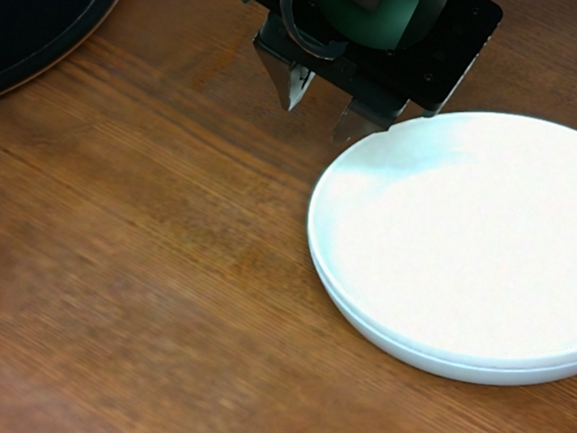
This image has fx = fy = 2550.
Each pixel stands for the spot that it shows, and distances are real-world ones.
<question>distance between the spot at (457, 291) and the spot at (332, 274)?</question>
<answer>6 centimetres</answer>
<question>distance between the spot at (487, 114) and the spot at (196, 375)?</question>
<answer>22 centimetres</answer>
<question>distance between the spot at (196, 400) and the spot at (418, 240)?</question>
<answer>15 centimetres</answer>
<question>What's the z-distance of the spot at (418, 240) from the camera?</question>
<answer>128 centimetres</answer>
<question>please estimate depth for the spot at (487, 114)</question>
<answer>132 centimetres</answer>
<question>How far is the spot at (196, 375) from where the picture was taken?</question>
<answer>122 centimetres</answer>
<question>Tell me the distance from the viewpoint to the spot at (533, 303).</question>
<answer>124 centimetres</answer>
